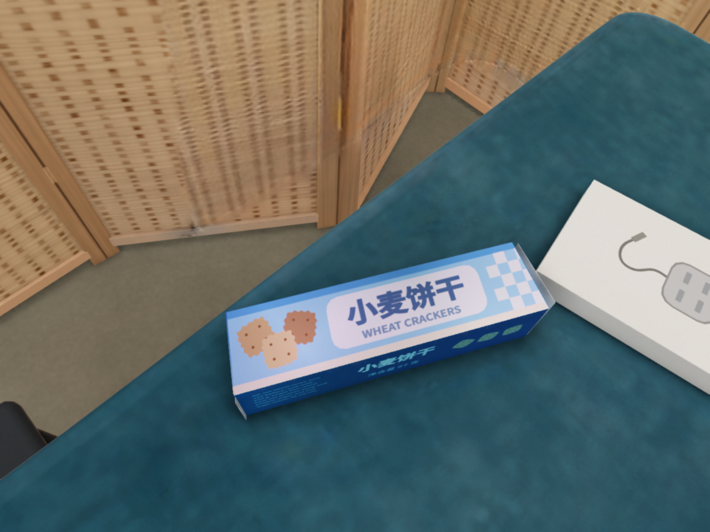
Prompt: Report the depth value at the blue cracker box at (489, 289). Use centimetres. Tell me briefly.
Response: Estimated at 36.0 centimetres.

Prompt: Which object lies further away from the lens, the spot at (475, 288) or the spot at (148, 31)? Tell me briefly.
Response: the spot at (148, 31)

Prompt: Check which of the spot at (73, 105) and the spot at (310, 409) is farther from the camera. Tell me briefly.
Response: Farther: the spot at (73, 105)

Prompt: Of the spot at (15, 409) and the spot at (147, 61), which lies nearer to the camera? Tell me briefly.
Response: The spot at (15, 409), I think.

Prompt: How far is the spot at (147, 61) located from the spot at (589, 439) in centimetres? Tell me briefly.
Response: My estimate is 79.8 centimetres.

